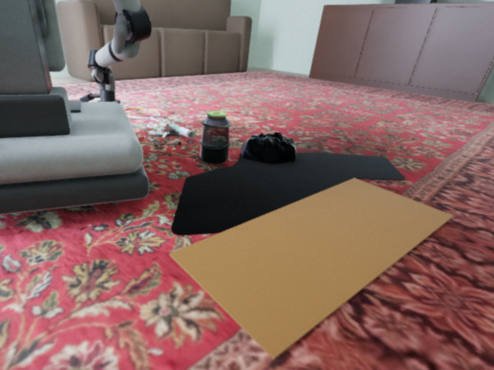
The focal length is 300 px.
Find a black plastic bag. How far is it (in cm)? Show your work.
Location: (266, 144)
Opposite edges: (241, 148), (295, 148)
Size in pixels = 295 - 241 = 54 px
Physical size ≈ 20.5 cm
Distance = focal length * physical size / size in pixels = 300 * 20.5 / 54 = 113.9 cm
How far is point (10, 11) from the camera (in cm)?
56.2
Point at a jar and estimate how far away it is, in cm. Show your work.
Location: (216, 154)
Opposite edges: (215, 117), (215, 164)
Size in pixels = 164 - 117 = 47 px
Physical size ≈ 16.4 cm
Distance = focal length * physical size / size in pixels = 300 * 16.4 / 47 = 104.7 cm
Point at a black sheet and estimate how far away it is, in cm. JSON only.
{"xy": [248, 181], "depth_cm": 98.6}
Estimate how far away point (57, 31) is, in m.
0.71
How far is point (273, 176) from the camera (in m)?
1.03
